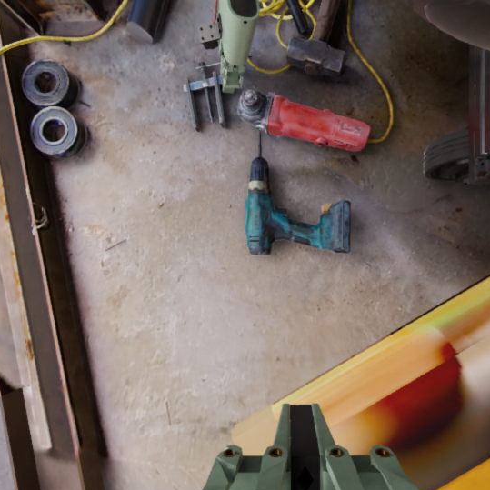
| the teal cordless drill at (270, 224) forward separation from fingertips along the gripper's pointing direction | 357 millimeters |
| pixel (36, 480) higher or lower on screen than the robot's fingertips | lower |
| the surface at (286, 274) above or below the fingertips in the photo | above |
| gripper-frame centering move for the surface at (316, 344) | right 51 millimeters, then down 56 millimeters |
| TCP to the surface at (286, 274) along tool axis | 407 millimeters |
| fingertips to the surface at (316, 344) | 415 millimeters |
